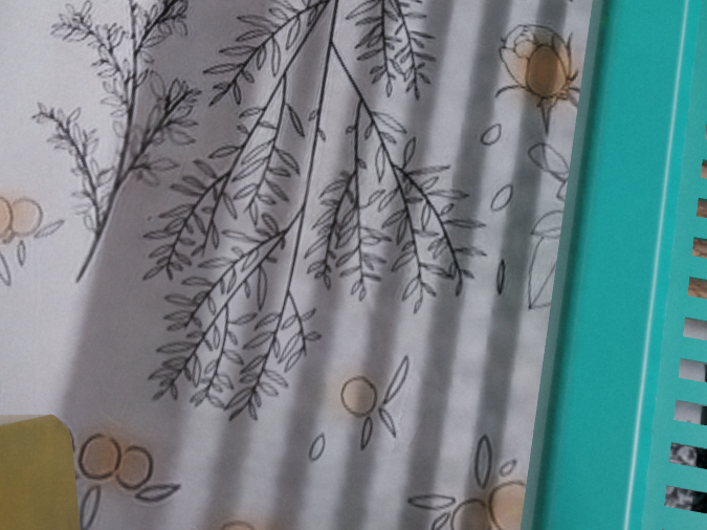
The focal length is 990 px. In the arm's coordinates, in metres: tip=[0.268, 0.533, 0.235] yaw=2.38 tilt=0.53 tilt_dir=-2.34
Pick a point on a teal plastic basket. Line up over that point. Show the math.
Teal plastic basket: at (653, 101)
Going straight down, the gripper lands at: (369, 505)
Offset right in the picture ≈ 0.031 m
Offset up in the picture ≈ 0.047 m
Picture right, in the arm's axes = (cos(yaw), sin(yaw)) = (cos(2.38), sin(2.38)) = (-0.724, 0.690)
Picture up, in the arm's axes = (-sin(yaw), cos(yaw)) = (-0.690, -0.724)
Move = offset right · picture right + offset up · picture up = 0.031 · (-0.724, 0.690) + 0.047 · (-0.690, -0.724) = (-0.055, -0.013) m
Target = tip + move = (0.268, 0.533) + (-0.055, -0.013) = (0.213, 0.520) m
Distance to move = √((-0.055)² + (-0.013)²) = 0.057 m
Lined up before the move (within 0.02 m)? 0.057 ≥ 0.02, so no
